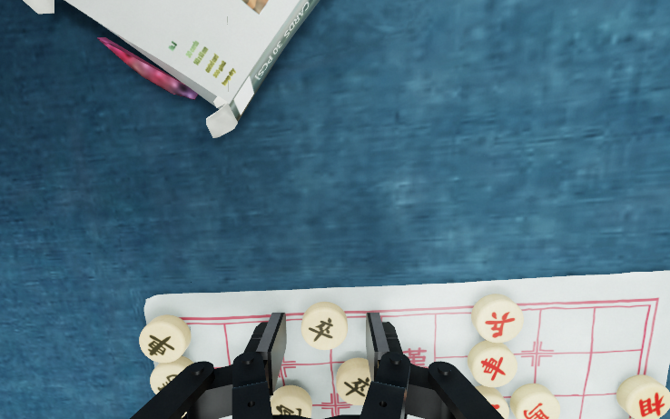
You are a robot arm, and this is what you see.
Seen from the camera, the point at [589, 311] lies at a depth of 184 millimeters.
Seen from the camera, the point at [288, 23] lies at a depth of 143 millimeters.
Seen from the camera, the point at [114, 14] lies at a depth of 140 millimeters.
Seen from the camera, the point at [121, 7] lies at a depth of 139 millimeters.
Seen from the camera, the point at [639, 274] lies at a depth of 179 millimeters.
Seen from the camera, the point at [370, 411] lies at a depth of 104 millimeters.
